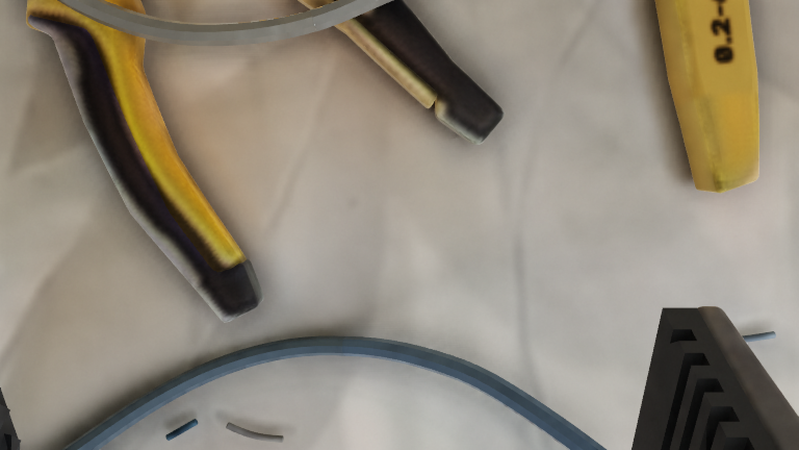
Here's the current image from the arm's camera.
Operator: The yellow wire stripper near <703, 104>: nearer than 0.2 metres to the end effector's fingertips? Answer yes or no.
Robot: yes
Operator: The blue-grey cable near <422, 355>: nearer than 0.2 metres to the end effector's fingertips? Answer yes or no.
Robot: yes
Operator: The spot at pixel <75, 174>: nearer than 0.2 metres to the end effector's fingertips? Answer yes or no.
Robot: yes
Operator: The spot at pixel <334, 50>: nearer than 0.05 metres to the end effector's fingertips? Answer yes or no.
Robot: no
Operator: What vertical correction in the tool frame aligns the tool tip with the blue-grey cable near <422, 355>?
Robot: down: 0.049 metres
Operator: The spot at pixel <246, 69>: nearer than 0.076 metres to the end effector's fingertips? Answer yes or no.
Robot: no
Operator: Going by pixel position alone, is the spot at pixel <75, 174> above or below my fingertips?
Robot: above
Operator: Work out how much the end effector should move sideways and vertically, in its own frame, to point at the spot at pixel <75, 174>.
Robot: left: 0.070 metres, down: 0.018 metres
